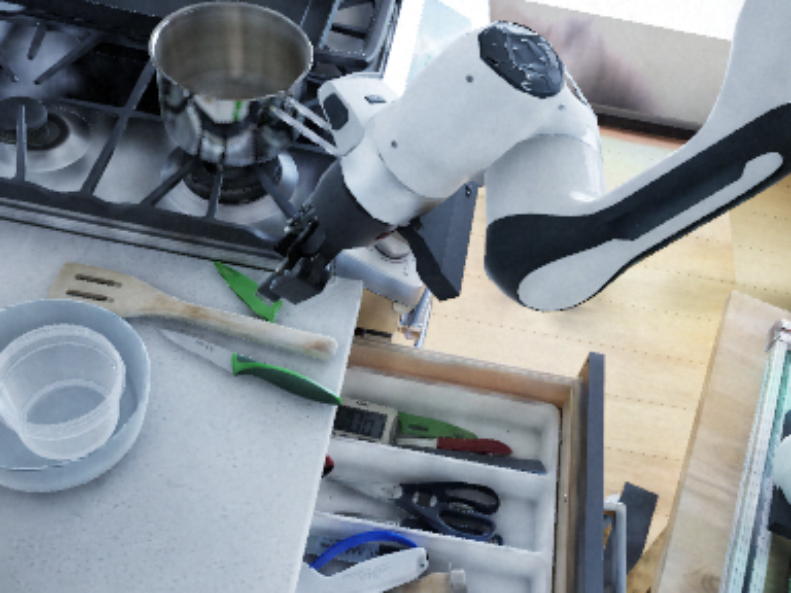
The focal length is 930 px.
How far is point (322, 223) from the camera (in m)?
0.78
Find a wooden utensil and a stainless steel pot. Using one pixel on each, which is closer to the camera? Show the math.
Wooden utensil: pixel (141, 301), depth ~ 94.5 cm
Stainless steel pot: pixel (225, 89), depth ~ 111.6 cm
Comparison: 94.5 < 111.6
Closer to the camera: wooden utensil
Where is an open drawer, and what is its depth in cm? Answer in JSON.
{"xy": [581, 552], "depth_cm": 92.2}
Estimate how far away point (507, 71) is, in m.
0.64
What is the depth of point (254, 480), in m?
0.86
